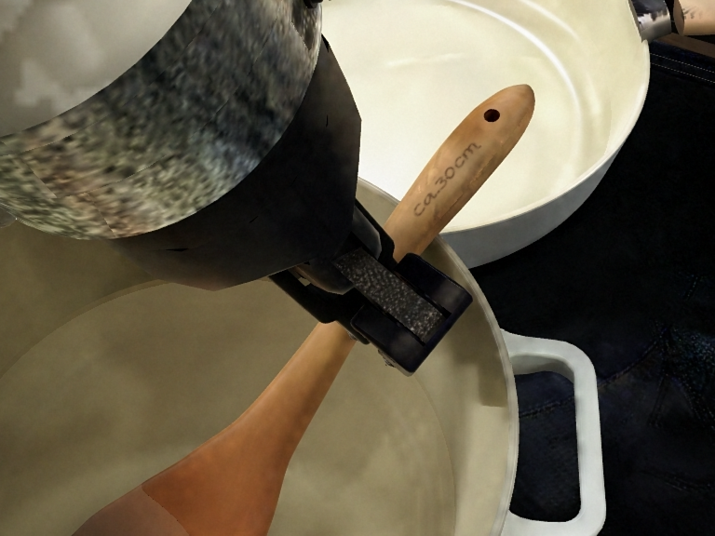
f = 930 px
<question>Could you estimate how far the wooden utensil seen at column 226, row 482 is from the camera?</question>
<answer>About 377 mm from the camera.</answer>
<question>Estimate how far from the lens pixel column 406, row 129 is.</question>
<answer>About 553 mm from the camera.</answer>
<question>How far do you reckon pixel column 326, row 152 is from the wooden utensil seen at column 226, row 482?</question>
<answer>I'd say 204 mm.</answer>
<question>If I'm looking through this camera, how far away is pixel column 373, row 16?</question>
<answer>I'd estimate 614 mm.</answer>
<question>Determine whether pixel column 346, row 114 or pixel column 9, row 223 is closer to the camera.</question>
<answer>That would be pixel column 9, row 223.</answer>
<question>Quick one: depth of pixel column 326, row 152?</question>
<answer>Maybe 216 mm.</answer>
<question>Is pixel column 547, row 363 less than 500 mm out from the lens?</question>
<answer>yes</answer>
<question>Let me know the depth of pixel column 235, row 424.</question>
<answer>Looks like 380 mm.</answer>
